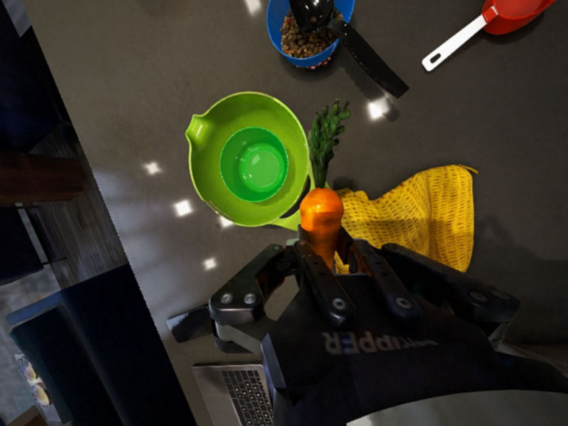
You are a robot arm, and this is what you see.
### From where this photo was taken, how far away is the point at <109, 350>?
Close to 114.4 centimetres.

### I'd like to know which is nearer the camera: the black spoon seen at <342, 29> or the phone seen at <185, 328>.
The black spoon is the nearer one.

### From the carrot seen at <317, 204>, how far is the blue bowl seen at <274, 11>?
Best guess: 31.8 centimetres.

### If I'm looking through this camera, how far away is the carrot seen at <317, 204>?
Close to 13.6 centimetres.

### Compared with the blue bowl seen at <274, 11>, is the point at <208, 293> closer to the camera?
No

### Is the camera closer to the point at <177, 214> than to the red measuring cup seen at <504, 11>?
No

